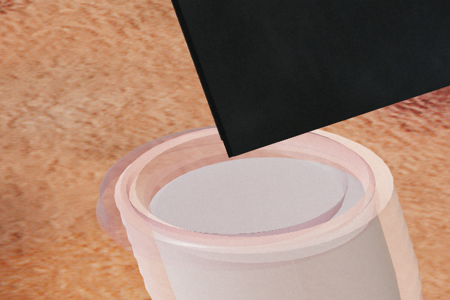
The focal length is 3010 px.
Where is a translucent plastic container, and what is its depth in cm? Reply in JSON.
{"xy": [263, 186], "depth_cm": 51.0}
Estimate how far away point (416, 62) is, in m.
0.31
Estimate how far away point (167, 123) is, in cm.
63.2
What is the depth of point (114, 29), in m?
0.68
